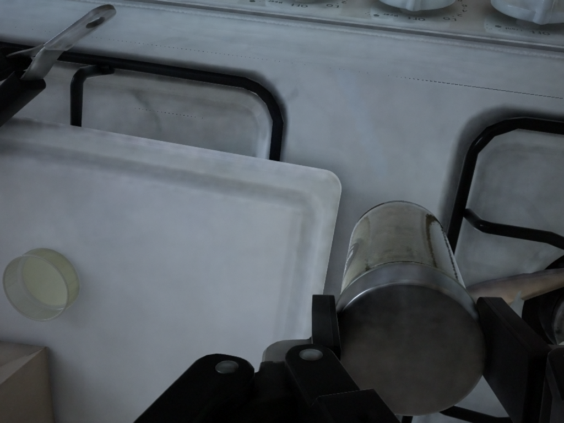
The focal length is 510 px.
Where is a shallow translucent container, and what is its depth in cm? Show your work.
Position in the image: (33, 277)
Endpoints: (15, 257), (65, 310)
Apparent size = sqrt((65 - 15)**2 + (310 - 257)**2) = 73 px
Physical size ~ 4.1 cm
Distance = focal length * physical size / apparent size = 510 * 4.1 / 73 = 28.6 cm
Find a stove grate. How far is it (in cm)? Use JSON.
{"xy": [104, 66], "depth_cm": 30.5}
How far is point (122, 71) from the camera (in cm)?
31.5
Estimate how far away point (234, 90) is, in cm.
30.7
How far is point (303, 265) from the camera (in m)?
0.277
